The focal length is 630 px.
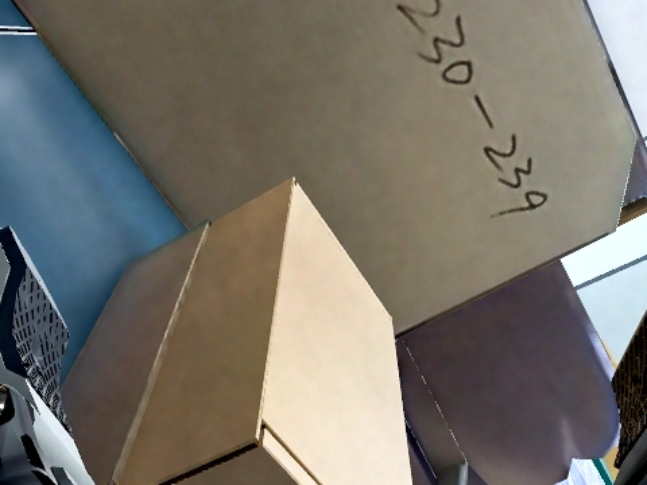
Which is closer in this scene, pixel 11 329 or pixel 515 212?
pixel 11 329

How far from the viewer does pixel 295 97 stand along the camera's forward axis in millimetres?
421

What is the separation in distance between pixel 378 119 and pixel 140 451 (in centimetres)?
27.9

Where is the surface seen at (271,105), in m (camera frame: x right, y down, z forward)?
(-0.035, -0.091, 0.424)

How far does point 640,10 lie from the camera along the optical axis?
0.450 meters

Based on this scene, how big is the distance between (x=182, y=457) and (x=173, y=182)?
28.5 cm

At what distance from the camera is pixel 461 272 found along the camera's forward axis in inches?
18.90

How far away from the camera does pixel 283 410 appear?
20.8 cm

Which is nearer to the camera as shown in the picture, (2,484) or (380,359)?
(2,484)

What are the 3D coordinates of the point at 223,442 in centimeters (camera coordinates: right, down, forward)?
(-3.0, 6.1, 19.3)

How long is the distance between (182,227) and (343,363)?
0.229 meters

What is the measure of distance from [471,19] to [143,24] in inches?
8.16

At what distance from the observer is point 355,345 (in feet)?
0.993

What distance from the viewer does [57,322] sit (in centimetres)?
11.9

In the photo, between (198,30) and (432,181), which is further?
(432,181)

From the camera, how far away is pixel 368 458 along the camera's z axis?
9.94 inches

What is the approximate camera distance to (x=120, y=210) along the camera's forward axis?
403 mm
